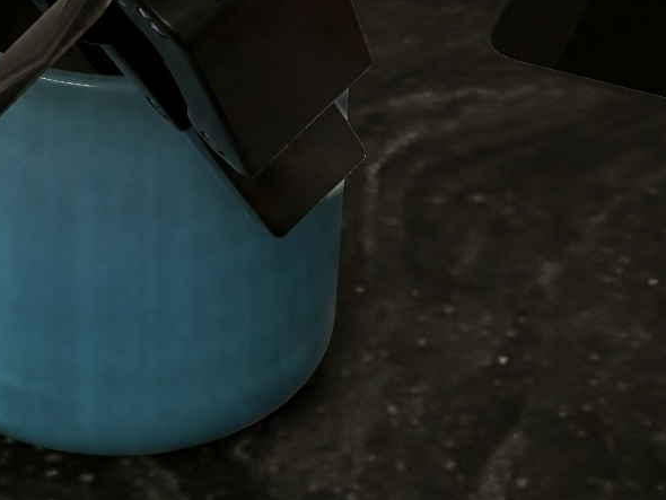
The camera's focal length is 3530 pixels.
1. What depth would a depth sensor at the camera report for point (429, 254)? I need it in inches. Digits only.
27.8
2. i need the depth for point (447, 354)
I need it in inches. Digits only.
26.7
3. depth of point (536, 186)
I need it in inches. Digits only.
28.7
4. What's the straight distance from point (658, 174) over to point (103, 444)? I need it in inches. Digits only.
6.2
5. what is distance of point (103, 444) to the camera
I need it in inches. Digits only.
25.0
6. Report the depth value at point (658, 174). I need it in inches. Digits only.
28.9
